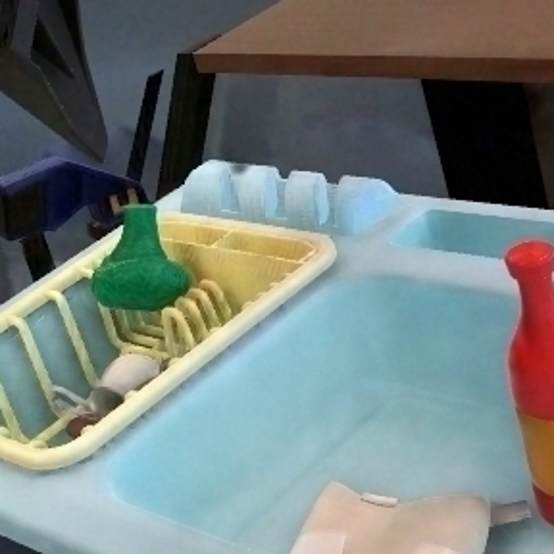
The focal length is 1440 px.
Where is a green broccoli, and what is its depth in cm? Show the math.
Location: (158, 285)
Opposite edges: (113, 249), (190, 285)
Size in the image = sqrt((190 - 113)**2 + (285 - 249)**2) = 85 px
Physical size ~ 4.2 cm
Depth = focal length * physical size / size in the image = 1440 * 4.2 / 85 = 71.2 cm
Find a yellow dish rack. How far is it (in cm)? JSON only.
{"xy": [233, 268], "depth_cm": 67.8}
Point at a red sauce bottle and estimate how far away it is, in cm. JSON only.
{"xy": [537, 354], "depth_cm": 50.2}
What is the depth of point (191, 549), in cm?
48.6
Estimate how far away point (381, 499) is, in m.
0.552
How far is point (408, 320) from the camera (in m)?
0.623
